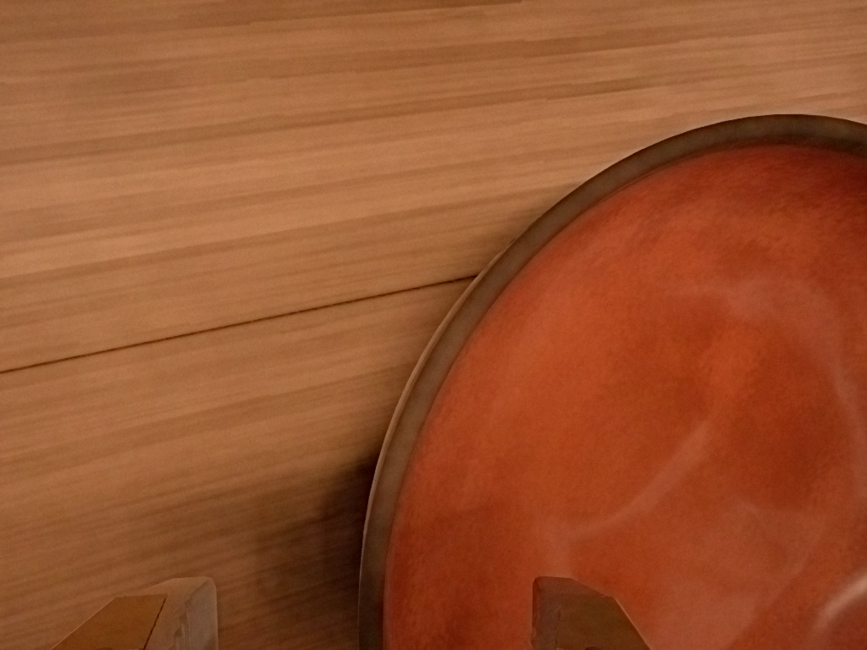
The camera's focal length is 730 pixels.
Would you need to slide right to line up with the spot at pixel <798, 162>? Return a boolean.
true

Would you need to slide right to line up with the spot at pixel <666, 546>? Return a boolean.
true

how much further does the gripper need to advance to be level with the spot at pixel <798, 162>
4.4 cm

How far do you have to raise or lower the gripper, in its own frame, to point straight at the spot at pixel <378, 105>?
up by 10.6 cm

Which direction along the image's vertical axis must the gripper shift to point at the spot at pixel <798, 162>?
up

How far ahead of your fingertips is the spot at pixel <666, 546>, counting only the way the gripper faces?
7.1 cm

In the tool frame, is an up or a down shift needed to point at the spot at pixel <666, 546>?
down

